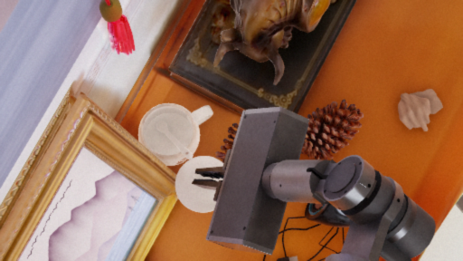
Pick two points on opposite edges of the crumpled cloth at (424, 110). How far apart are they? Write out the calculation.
Physical size ≈ 7.1 cm
Edge pixels: (398, 115), (443, 107)
Size in pixels = √((443 − 398)² + (115 − 107)²) = 46 px
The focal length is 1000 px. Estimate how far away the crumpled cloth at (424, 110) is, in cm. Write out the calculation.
Depth = focal length × physical size ÷ size in pixels = 1000 × 7.1 ÷ 46 = 154.3 cm
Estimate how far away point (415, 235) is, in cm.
103.8
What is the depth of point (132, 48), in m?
1.170
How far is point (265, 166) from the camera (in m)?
1.133
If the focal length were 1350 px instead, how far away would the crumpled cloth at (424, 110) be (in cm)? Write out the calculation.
Depth = focal length × physical size ÷ size in pixels = 1350 × 7.1 ÷ 46 = 208.4 cm
